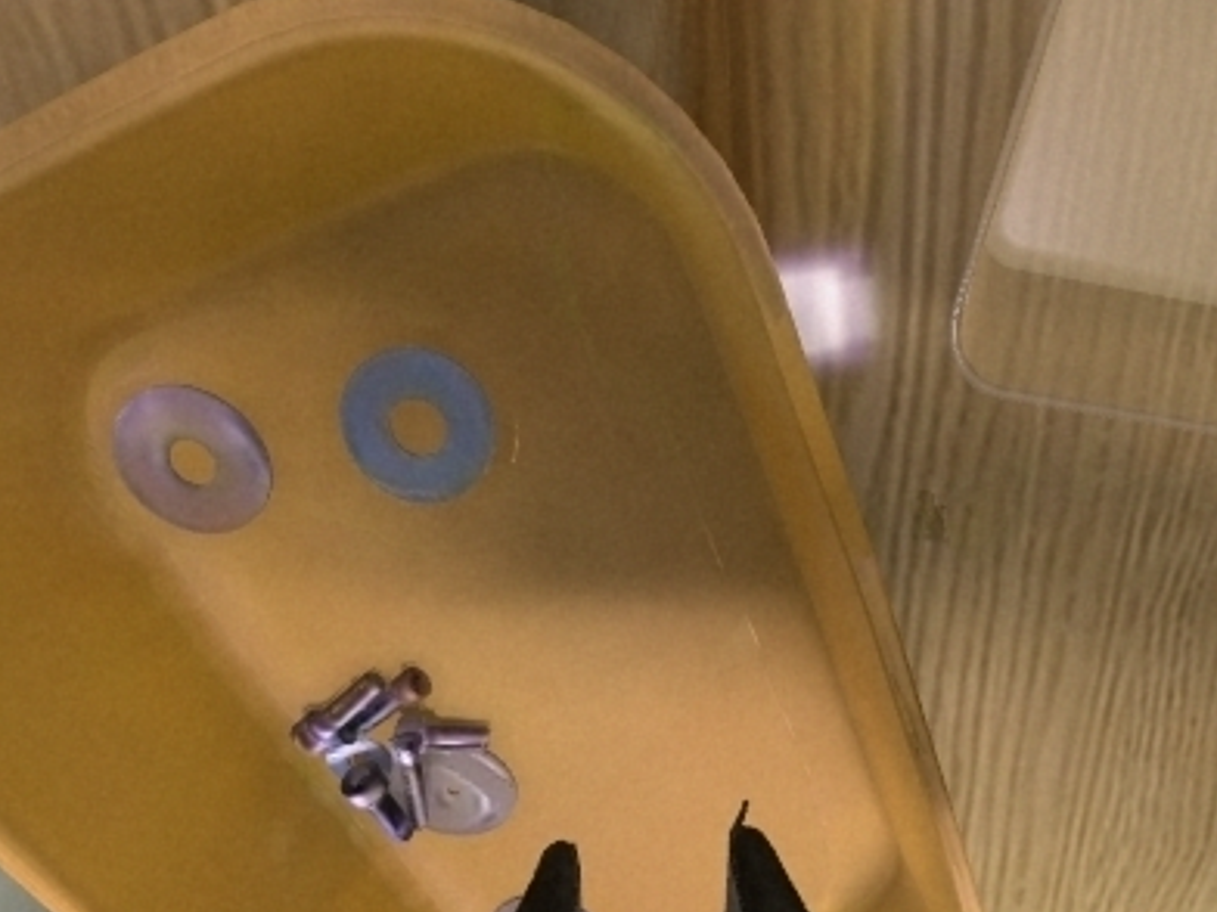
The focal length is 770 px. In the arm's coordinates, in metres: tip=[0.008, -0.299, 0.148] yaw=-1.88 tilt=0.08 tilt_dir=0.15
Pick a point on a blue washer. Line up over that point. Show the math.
Blue washer: at (461, 457)
Going straight down, the gripper lands at: (666, 558)
Error right in the picture ≈ -0.043 m
Error up in the picture ≈ 0.024 m
Picture right, in the arm's axes = (cos(yaw), sin(yaw)) = (cos(-1.88), sin(-1.88)) = (-0.304, -0.953)
Picture up, in the arm's axes = (-sin(yaw), cos(yaw)) = (0.953, -0.304)
Move = error right × picture right + error up × picture up = -0.043 × (-0.304, -0.953) + 0.024 × (0.953, -0.304) = (0.036, 0.034) m
Goal = tip + move = (0.008, -0.299) + (0.036, 0.034) = (0.044, -0.265) m
Length of the move = √(0.036² + 0.034²) = 0.050 m
Lined up before moving (within 0.02 m)? 0.050 ≥ 0.02, so no
